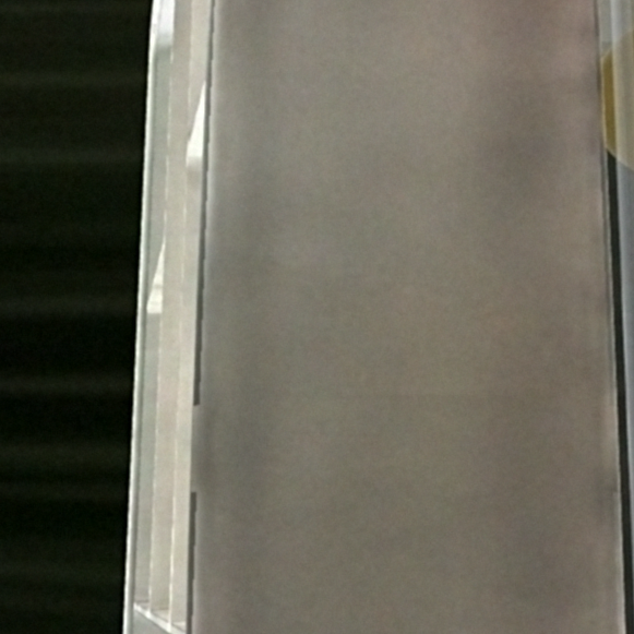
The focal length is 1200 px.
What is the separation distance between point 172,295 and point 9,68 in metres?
0.316

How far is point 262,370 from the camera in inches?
3.29

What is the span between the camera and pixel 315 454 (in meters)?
0.082

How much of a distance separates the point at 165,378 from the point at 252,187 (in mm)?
101

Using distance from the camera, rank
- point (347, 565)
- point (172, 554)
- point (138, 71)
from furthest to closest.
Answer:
point (138, 71) → point (172, 554) → point (347, 565)

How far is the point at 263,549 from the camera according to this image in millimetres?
81

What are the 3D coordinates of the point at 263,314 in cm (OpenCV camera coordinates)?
(-0.4, 0.0, 8.4)

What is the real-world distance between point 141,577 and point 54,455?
258mm

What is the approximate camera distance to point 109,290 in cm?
47.3

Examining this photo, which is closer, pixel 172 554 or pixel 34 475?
pixel 172 554

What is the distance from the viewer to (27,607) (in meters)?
0.478

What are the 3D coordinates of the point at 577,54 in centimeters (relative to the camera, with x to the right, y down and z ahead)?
(1.9, -1.9, 8.8)

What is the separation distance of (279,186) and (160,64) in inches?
6.68

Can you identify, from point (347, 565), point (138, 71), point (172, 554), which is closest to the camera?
point (347, 565)

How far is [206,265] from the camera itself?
85 mm

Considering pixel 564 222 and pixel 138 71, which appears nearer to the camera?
pixel 564 222

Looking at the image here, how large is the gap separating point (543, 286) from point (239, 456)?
2.4 cm

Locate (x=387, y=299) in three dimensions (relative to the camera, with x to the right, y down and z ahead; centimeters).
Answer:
(0.5, -0.1, 8.4)

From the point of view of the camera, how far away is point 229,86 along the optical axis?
8.8 centimetres

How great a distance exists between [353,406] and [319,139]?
0.020 metres

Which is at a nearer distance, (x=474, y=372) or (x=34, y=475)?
(x=474, y=372)

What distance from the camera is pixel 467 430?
8.2 cm

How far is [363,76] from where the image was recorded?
8.8 centimetres
